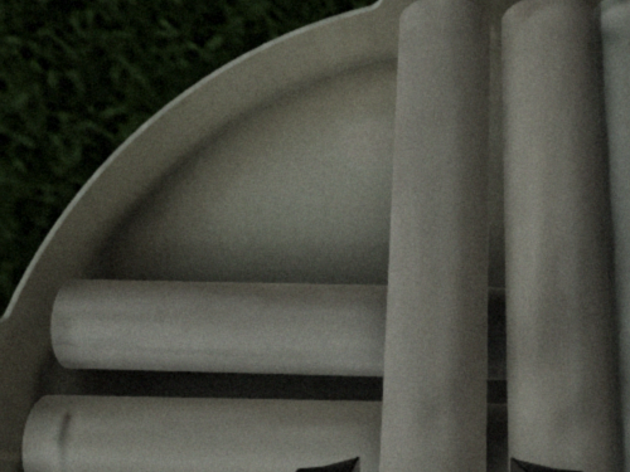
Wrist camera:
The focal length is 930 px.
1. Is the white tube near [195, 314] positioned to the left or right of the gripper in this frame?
Left.
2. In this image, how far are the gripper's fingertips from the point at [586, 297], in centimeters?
6.5 cm.
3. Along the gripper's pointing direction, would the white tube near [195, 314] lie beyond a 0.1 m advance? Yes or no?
No.
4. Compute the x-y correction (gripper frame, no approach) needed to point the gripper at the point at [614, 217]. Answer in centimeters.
Right: 5.3 cm / up: 6.1 cm.
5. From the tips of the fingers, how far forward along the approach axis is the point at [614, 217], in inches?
1.7 in.
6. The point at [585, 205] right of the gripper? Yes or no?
Yes.
